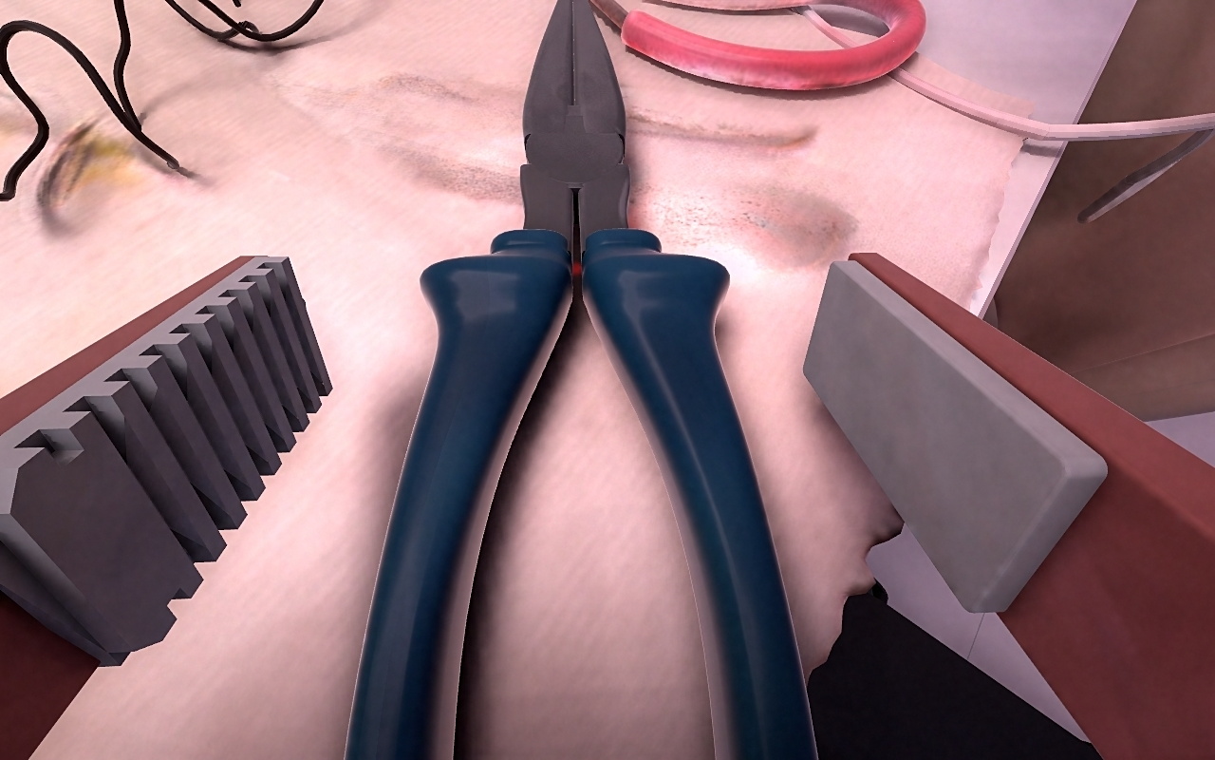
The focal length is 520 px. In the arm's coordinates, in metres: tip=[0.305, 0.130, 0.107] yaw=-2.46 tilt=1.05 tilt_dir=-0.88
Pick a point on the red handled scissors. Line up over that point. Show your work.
Red handled scissors: at (912, 13)
Spot straight below the gripper: (575, 394)
Offset right in the image ≈ 0.091 m
Offset up in the image ≈ 0.104 m
Image right, in the arm's axes = (cos(yaw), sin(yaw)) = (cos(-2.46), sin(-2.46)) = (-0.777, -0.630)
Image up, in the arm's axes = (-sin(yaw), cos(yaw)) = (0.630, -0.777)
Move = offset right * image right + offset up * image up = 0.091 * (-0.777, -0.630) + 0.104 * (0.630, -0.777) = (-0.005, -0.138) m
Target = tip + move = (0.305, 0.130) + (-0.005, -0.138) = (0.300, -0.008) m
Distance to move = sqrt((-0.005)^2 + (-0.138)^2) = 0.138 m
Already lined up (within 0.02 m)? 0.138 >= 0.02, so no
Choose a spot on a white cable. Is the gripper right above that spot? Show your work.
White cable: at (1205, 123)
Spot straight below the gripper: (575, 394)
Offset right in the image ≈ 0.154 m
Offset up in the image ≈ 0.066 m
Image right, in the arm's axes = (cos(yaw), sin(yaw)) = (cos(-2.46), sin(-2.46)) = (-0.777, -0.630)
Image up, in the arm's axes = (-sin(yaw), cos(yaw)) = (0.630, -0.777)
Move = offset right * image right + offset up * image up = 0.154 * (-0.777, -0.630) + 0.066 * (0.630, -0.777) = (-0.078, -0.148) m
Target = tip + move = (0.305, 0.130) + (-0.078, -0.148) = (0.227, -0.018) m
Distance to move = sqrt((-0.078)^2 + (-0.148)^2) = 0.167 m
Lined up (within 0.02 m)? 0.167 >= 0.02, so no
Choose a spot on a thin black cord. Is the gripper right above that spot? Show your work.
Thin black cord: at (28, 158)
Spot straight below the gripper: (575, 394)
Offset right in the image ≈ -0.115 m
Offset up in the image ≈ 0.056 m
Image right, in the arm's axes = (cos(yaw), sin(yaw)) = (cos(-2.46), sin(-2.46)) = (-0.777, -0.630)
Image up, in the arm's axes = (-sin(yaw), cos(yaw)) = (0.630, -0.777)
Move = offset right * image right + offset up * image up = -0.115 * (-0.777, -0.630) + 0.056 * (0.630, -0.777) = (0.125, 0.029) m
Target = tip + move = (0.305, 0.130) + (0.125, 0.029) = (0.430, 0.159) m
Distance to move = sqrt(0.125^2 + 0.029^2) = 0.128 m
Lined up (within 0.02 m)? 0.128 >= 0.02, so no
